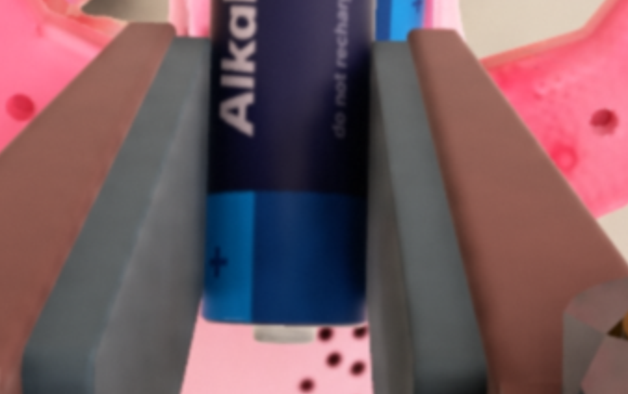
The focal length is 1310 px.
The surface at <394, 23> is how far from the camera? Answer in cm. A rough figure will do. Number only. -> 16
Who is nearer to the camera, the surface at <255, 363> or the surface at <435, 131>? -> surface at <435, 131>
What's the spatial distance between the surface at <394, 23> and the surface at <363, 123>? Answer in cm. A rough figure will do. Number only. -> 6
What's the camera's distance to the surface at <363, 123>? Answer in cm. A rough figure will do. Number only. -> 11
Assess if the surface at <415, 274> is at a larger distance from the camera than the surface at <385, 125>. -> no
Give the 3D distance separating the surface at <255, 363> and the surface at <385, 125>. Answer in cm. A rough figure will do. Number only. -> 7
What is the distance between the camera and the surface at <493, 341>? Answer in cm. A rough figure will do. Number only. -> 5
